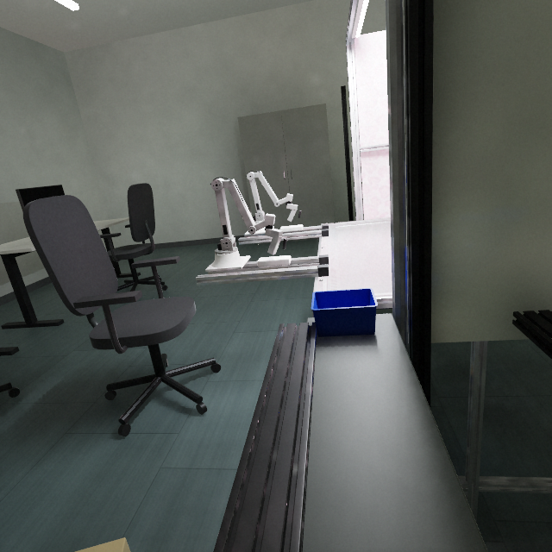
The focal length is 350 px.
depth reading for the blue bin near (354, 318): 78.7 cm
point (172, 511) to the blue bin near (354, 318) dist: 104.0 cm
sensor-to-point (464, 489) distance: 106.6 cm
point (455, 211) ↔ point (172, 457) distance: 144.6 cm
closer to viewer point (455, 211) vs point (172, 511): Point (455, 211)
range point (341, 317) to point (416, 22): 56.5 cm
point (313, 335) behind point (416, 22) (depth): 18.4 cm
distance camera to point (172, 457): 151.1 cm
